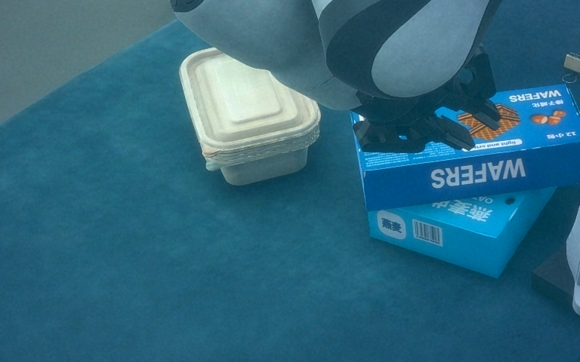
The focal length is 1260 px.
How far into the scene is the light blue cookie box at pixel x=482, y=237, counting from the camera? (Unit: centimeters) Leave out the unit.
113
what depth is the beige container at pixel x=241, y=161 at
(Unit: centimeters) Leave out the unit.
125
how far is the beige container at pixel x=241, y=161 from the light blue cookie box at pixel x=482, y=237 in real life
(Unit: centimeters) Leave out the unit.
26
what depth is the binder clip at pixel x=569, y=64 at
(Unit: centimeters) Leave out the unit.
137
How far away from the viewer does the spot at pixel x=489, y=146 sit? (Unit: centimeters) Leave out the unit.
114
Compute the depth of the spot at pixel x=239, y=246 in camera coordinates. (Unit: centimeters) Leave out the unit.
123
